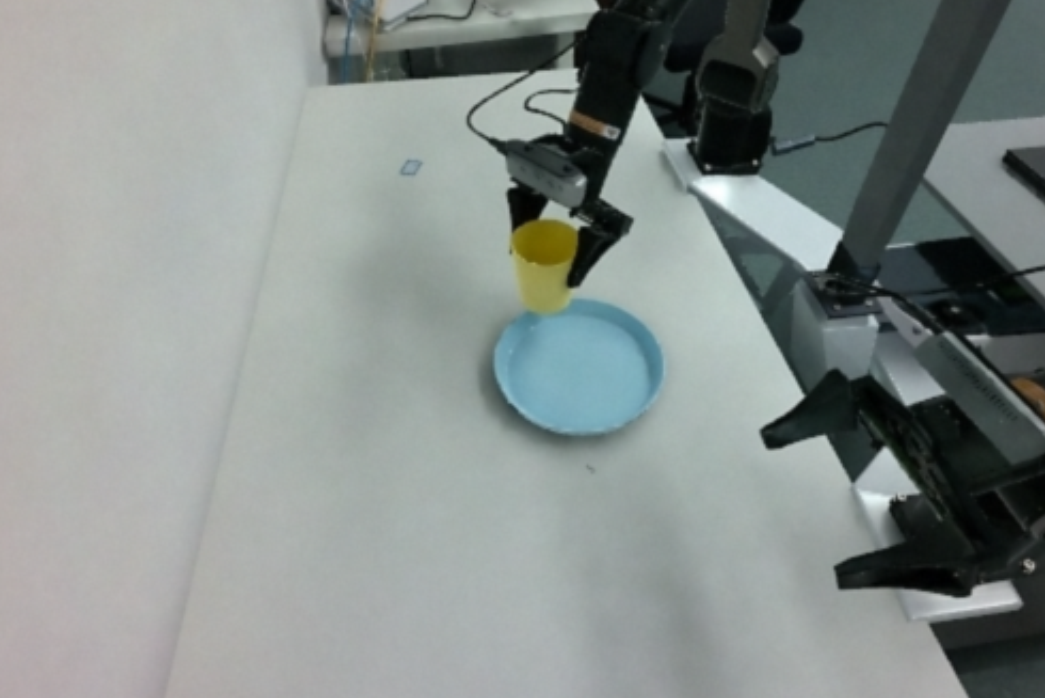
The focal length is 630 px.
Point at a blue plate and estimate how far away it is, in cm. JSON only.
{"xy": [604, 355], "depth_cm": 70.5}
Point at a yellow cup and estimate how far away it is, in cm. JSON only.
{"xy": [547, 280], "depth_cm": 64.0}
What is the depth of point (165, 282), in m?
0.54
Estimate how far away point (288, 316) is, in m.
0.75
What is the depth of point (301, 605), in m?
0.52
